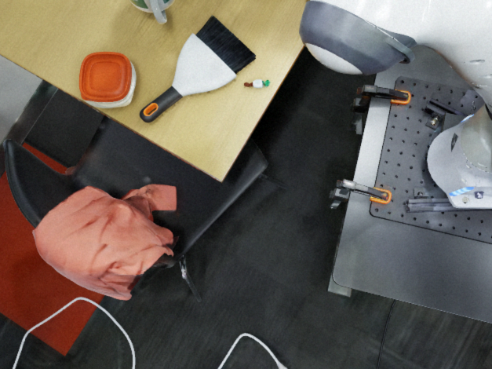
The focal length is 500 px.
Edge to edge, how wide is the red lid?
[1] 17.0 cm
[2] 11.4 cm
[2]
